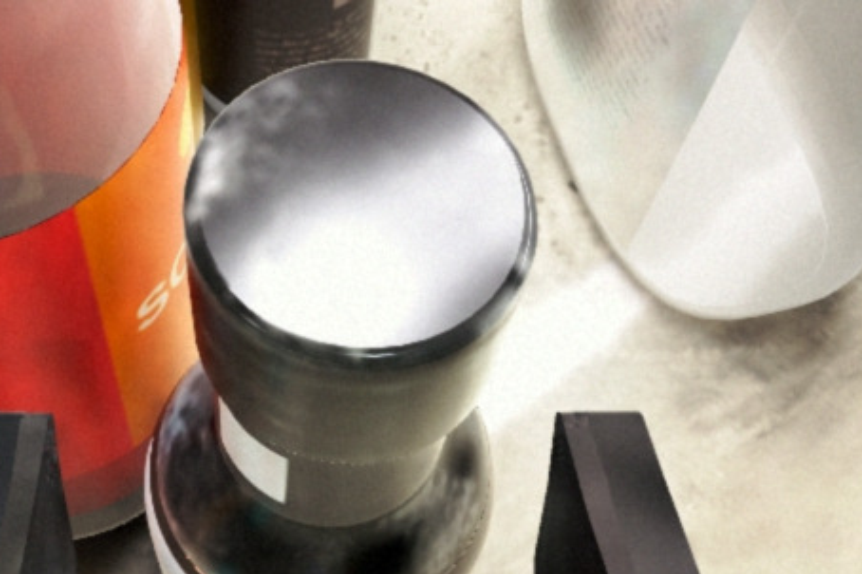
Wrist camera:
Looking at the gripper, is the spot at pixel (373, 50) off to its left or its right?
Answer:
Easy: right.
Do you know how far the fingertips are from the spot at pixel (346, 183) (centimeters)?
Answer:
My estimate: 2.8 centimeters.
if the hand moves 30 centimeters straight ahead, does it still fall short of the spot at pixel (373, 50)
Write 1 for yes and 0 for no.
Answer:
0
